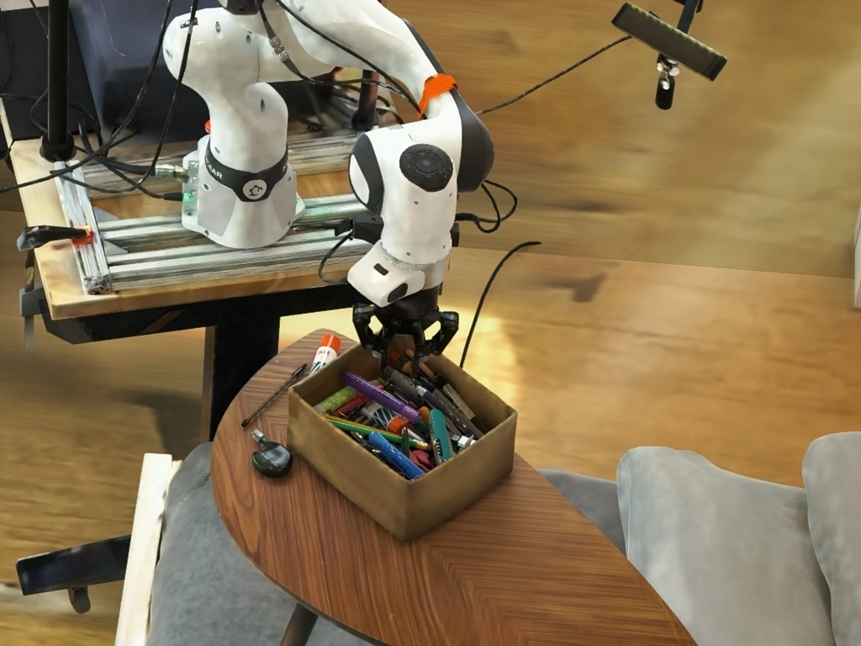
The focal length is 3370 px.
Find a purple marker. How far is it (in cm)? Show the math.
Location: (357, 380)
Edge pixels: (343, 375), (402, 408)
Span in the image = √((402 - 343)² + (408 - 375)²) = 68 px
Physical span ≈ 9.3 cm
Depth = focal length · physical span / span in the image = 3370 · 9.3 / 68 = 460.9 cm
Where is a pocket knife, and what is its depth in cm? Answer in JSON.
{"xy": [438, 441], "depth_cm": 435.9}
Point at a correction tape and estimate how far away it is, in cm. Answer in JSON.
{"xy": [275, 468], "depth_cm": 438.1}
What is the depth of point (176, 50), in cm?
472.2
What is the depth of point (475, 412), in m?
4.428
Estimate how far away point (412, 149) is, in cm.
412.8
